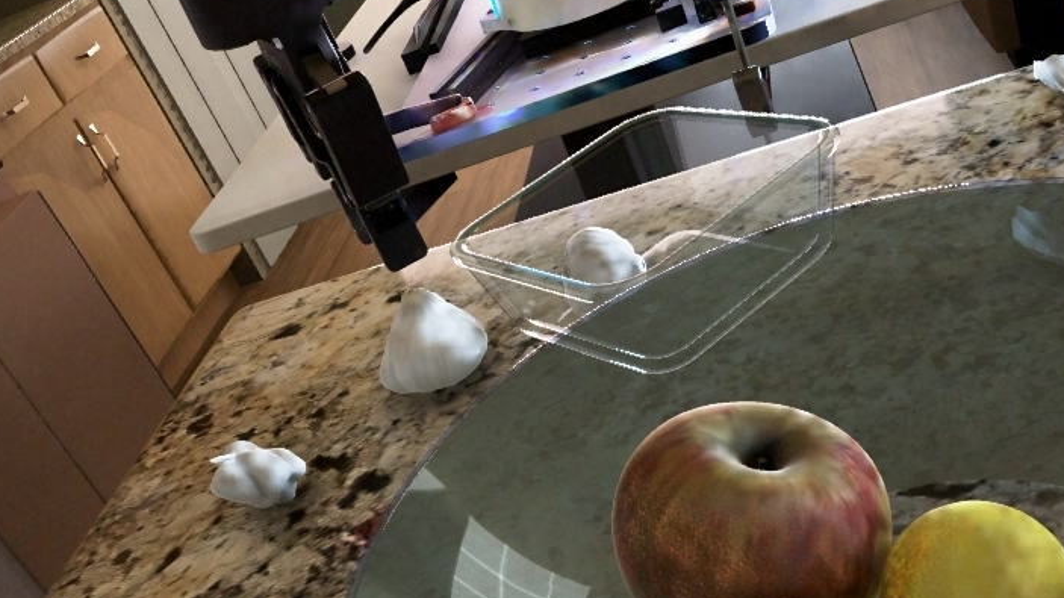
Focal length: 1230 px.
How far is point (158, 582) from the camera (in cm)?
58.9
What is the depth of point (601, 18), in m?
1.003
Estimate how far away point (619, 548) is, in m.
0.363
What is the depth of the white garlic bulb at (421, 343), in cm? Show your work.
Actual span ≈ 5.0 cm
Edge pixels: (389, 333), (479, 363)
Span in pixels = √((479 - 389)² + (363 - 333)²) = 95 px
Distance from the camera = focal length · actual span / span in pixels = 1230 · 5.0 / 95 = 64.7 cm
